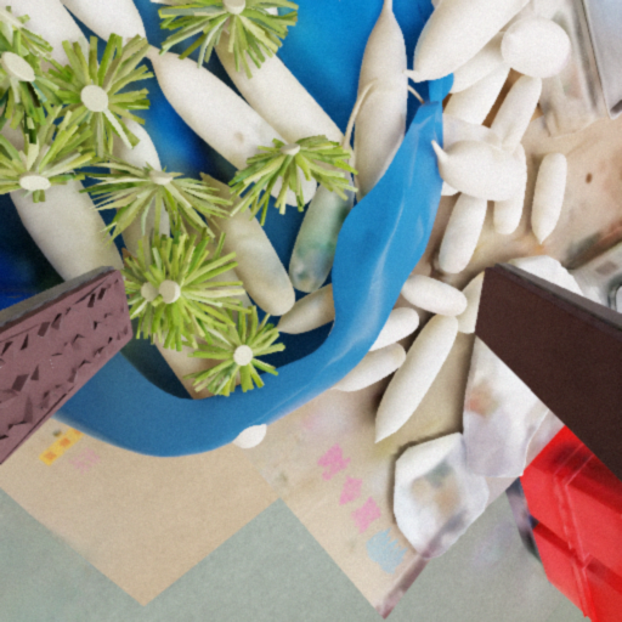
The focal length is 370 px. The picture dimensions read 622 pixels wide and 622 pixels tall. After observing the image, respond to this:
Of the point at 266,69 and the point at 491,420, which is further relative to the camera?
the point at 491,420

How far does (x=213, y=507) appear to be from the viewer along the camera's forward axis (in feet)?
4.762

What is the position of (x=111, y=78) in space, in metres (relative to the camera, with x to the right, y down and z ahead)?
(-0.187, -0.218, 0.344)

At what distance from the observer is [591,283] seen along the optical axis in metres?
0.758

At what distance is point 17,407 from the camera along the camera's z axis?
2.41 inches

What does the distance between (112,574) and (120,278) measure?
66.33 inches

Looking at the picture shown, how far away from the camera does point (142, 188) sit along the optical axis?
0.367 metres

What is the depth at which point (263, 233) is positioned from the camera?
0.452 metres

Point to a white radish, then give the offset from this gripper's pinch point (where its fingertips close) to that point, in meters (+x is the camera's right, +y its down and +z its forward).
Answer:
(243,130), offset (-0.074, -0.199, 0.311)

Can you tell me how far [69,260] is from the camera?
35.8 cm

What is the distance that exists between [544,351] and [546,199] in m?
0.776

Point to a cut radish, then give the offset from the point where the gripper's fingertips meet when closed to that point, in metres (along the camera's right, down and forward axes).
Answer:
(243, 356), offset (-0.073, 0.052, 0.305)

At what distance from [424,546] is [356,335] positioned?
498 millimetres

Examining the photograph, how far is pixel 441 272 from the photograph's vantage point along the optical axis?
2.148ft

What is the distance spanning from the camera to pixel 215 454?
4.672ft

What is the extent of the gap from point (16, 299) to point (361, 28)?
462mm

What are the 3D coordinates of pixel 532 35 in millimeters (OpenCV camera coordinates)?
(279, -346, 462)

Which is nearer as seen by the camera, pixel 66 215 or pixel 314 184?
pixel 66 215

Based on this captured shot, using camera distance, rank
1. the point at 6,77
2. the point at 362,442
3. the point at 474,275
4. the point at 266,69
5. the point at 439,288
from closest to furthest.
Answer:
the point at 6,77 < the point at 266,69 < the point at 439,288 < the point at 362,442 < the point at 474,275
